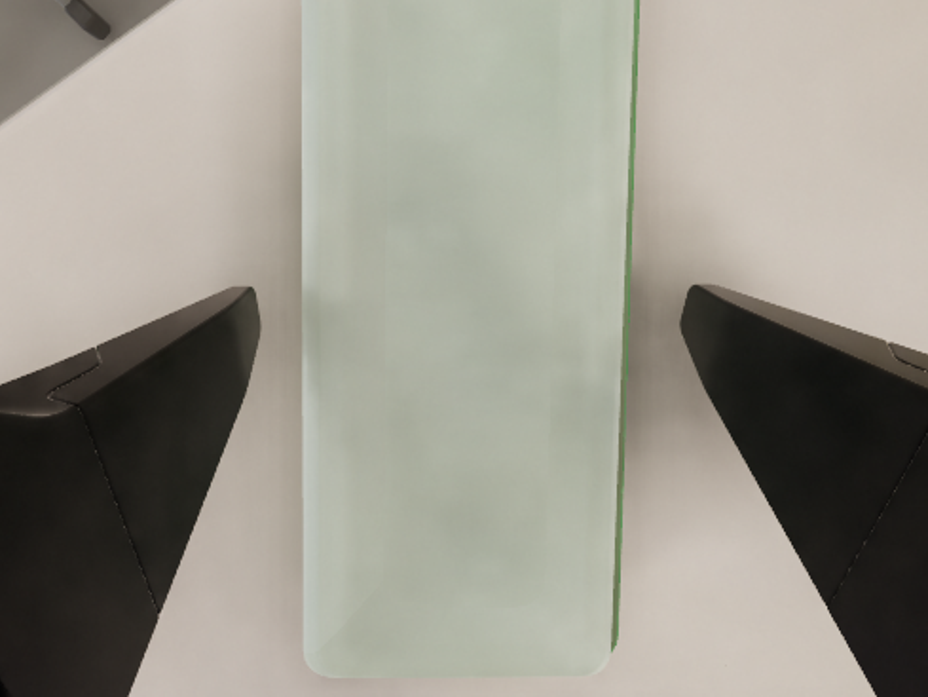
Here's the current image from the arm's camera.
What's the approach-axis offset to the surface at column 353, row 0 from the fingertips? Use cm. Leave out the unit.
1.6
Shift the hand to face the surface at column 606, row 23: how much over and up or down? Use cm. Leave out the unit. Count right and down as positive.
[2.4, -5.1]
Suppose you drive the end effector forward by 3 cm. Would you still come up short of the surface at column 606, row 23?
No
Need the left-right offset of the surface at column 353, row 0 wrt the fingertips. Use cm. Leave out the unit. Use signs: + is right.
-2.2
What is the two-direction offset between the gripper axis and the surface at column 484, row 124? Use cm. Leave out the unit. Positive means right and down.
[0.2, -3.5]
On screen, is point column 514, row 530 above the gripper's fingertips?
No
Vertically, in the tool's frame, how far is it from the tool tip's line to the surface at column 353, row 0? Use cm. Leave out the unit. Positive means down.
-5.5
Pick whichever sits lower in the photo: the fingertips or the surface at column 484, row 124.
The fingertips
